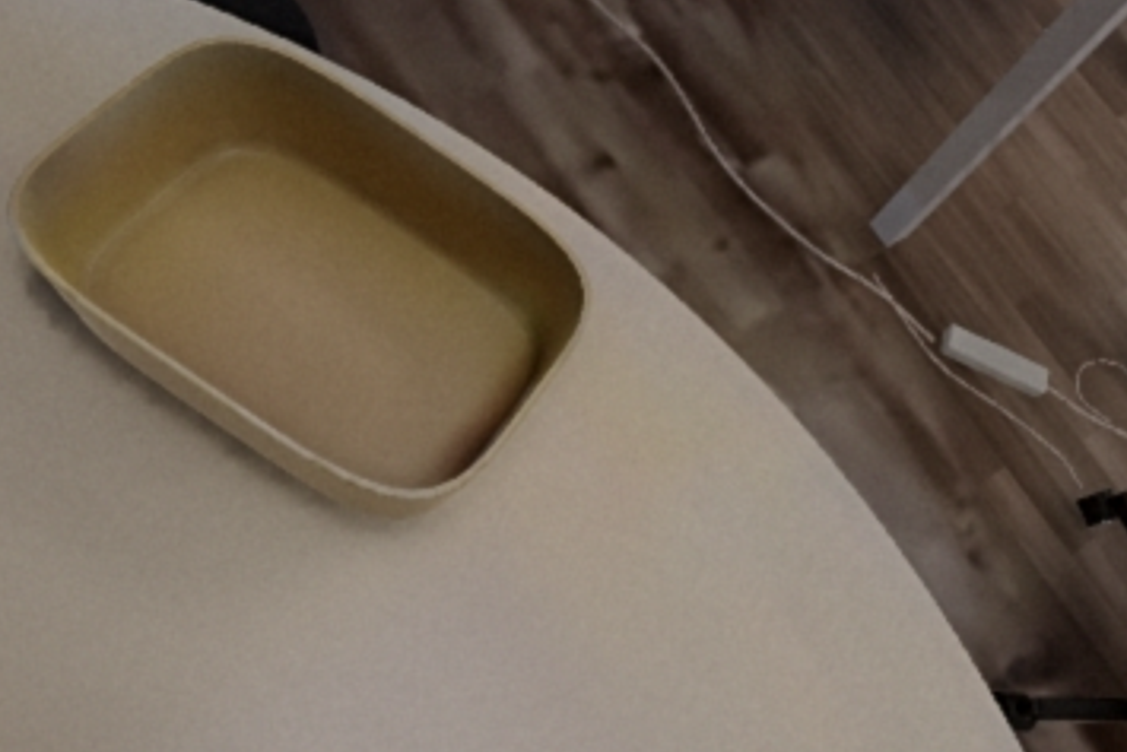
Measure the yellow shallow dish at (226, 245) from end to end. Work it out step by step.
True size: about 17.3 cm
Edges: (86, 115), (523, 421)
Apparent size = sqrt((523 - 86)^2 + (421 - 115)^2) = 533 px
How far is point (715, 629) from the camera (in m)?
0.317
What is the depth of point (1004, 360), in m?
1.379
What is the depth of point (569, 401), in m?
0.336
